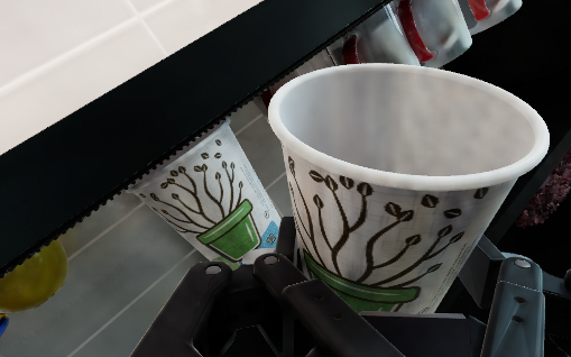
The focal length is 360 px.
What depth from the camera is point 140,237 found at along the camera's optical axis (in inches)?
20.82

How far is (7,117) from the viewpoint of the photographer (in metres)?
0.460

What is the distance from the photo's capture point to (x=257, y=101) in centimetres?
53.7

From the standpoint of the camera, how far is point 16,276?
0.363 meters

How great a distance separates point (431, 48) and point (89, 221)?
489 millimetres

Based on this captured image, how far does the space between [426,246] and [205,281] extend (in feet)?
0.220

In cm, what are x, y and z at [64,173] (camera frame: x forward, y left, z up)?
(19.8, 11.6, 0.2)

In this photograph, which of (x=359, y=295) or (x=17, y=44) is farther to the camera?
(x=17, y=44)

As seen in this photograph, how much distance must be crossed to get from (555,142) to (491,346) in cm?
53.3

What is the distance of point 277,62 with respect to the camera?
0.816 ft

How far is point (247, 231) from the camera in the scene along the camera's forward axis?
25.8cm

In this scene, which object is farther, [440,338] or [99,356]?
[99,356]

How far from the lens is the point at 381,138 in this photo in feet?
0.552

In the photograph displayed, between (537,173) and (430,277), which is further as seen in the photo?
(537,173)

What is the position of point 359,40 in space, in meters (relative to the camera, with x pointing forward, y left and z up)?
(0.363, -0.076, 0.139)

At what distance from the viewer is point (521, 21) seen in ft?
2.117

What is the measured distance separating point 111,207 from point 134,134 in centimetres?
34.3

